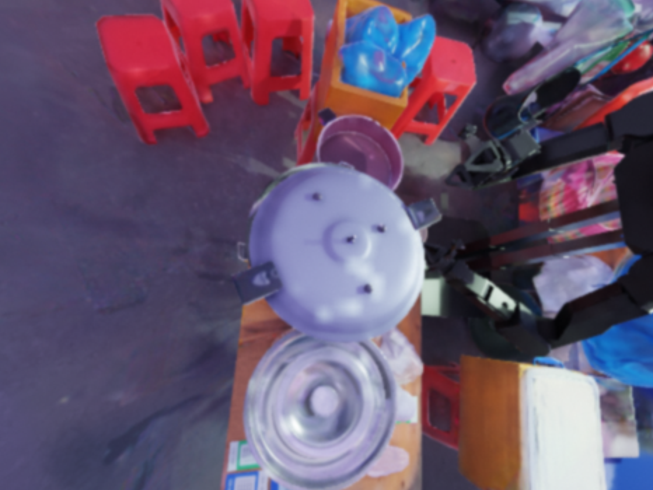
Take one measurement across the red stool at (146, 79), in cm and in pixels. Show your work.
Actual size ≈ 32.9 cm
Edge pixels: (118, 92), (183, 63)
Apparent size = √((183 - 118)² + (92 - 63)²) = 71 px
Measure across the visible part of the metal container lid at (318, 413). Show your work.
Actual size ≈ 31.3 cm
Edge pixels: (243, 404), (395, 424)
Apparent size = √((395 - 243)² + (424 - 404)²) = 153 px
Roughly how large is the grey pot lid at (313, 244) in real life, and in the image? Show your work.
Actual size ≈ 35.0 cm
Edge pixels: (252, 221), (421, 287)
Apparent size = √((421 - 252)² + (287 - 221)²) = 181 px
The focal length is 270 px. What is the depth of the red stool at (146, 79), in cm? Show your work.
Depth = focal length × actual size / apparent size = 270 × 32.9 / 71 = 125.1 cm
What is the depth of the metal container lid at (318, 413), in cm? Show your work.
Depth = focal length × actual size / apparent size = 270 × 31.3 / 153 = 55.2 cm
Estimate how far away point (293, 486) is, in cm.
49.5
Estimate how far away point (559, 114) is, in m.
1.57
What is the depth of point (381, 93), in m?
0.98
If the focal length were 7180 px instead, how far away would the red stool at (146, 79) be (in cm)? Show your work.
Depth = focal length × actual size / apparent size = 7180 × 32.9 / 71 = 3327.1 cm
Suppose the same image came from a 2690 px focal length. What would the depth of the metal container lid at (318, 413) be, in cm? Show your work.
Depth = focal length × actual size / apparent size = 2690 × 31.3 / 153 = 550.3 cm
